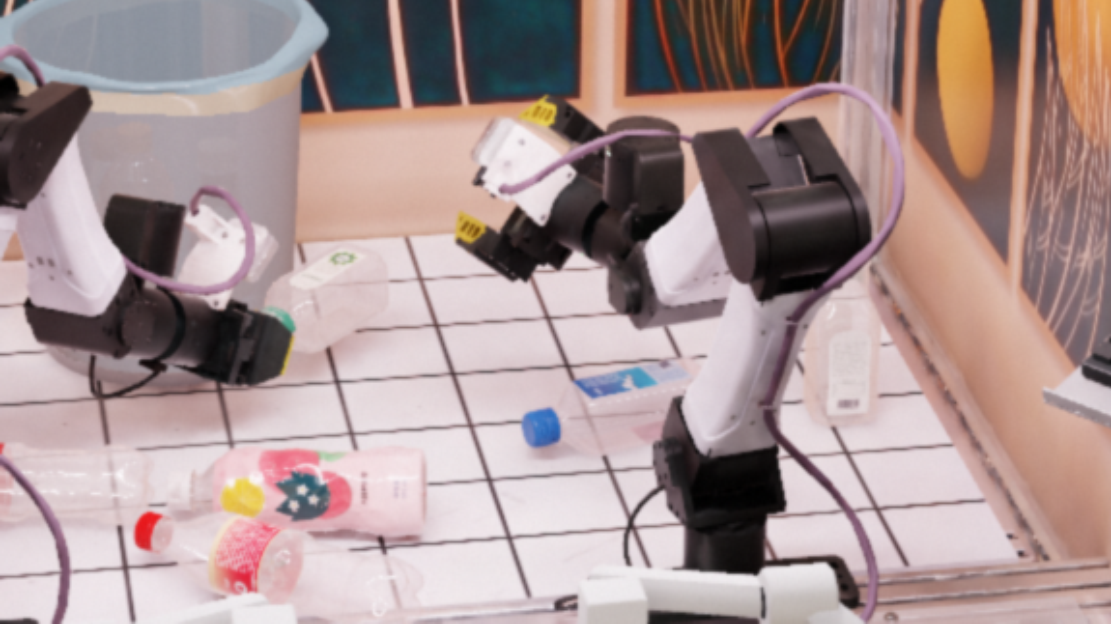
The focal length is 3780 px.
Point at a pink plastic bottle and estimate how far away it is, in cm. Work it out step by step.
Location: (306, 501)
Edge pixels: (184, 491), (427, 491)
Span in pixels = 427 - 184 = 243 px
Real span ≈ 19.1 cm
Distance = focal length * real span / span in pixels = 3780 * 19.1 / 243 = 297.1 cm
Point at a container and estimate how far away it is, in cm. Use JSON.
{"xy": [248, 51], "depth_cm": 331.7}
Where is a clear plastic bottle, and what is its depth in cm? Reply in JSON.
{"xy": [286, 574], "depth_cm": 282.9}
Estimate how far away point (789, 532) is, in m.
3.006
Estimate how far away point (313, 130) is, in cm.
351.2
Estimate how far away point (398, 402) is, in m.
3.201
